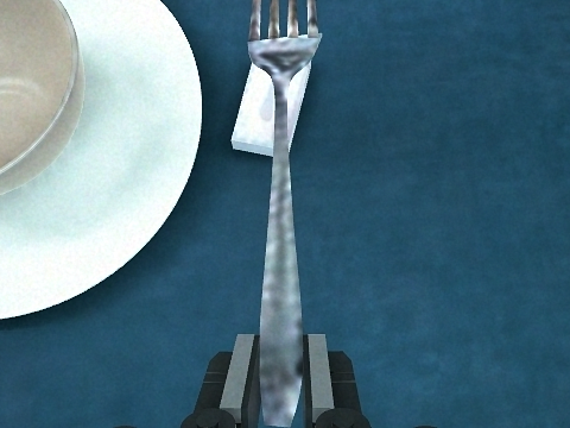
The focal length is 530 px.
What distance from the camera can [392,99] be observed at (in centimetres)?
29.4

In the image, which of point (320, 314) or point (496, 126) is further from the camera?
point (496, 126)

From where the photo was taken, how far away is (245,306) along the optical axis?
0.26 metres

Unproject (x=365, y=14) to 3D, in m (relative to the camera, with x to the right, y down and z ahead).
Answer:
(0.047, -0.116, 0.310)

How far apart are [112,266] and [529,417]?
0.21 m

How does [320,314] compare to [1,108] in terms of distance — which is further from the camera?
[1,108]

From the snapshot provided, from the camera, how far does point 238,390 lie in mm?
130

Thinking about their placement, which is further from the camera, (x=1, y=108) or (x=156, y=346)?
(x=1, y=108)

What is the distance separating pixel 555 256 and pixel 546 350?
0.05 metres

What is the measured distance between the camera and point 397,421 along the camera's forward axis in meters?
0.25

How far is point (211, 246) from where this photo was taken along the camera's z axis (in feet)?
0.90

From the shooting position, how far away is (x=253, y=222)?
0.28 meters

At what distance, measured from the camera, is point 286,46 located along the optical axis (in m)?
0.19

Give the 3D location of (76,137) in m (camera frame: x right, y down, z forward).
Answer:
(-0.112, -0.041, 0.289)

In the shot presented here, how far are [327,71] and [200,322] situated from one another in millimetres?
153

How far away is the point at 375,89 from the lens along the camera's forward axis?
29.6cm

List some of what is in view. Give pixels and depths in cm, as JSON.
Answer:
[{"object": "silver fork", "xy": [289, 56], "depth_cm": 19.0}]

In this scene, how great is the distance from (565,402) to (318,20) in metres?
0.24
